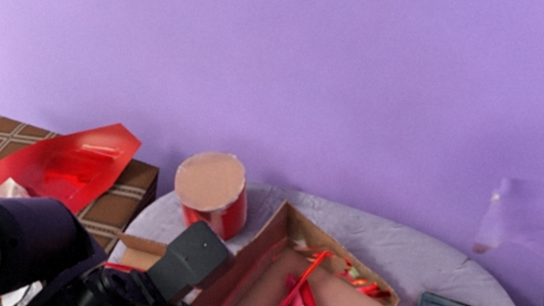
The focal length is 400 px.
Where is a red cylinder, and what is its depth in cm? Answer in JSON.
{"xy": [200, 191], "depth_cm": 71.6}
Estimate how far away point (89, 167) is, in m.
0.880
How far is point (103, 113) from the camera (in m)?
1.023
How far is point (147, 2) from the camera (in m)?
0.659
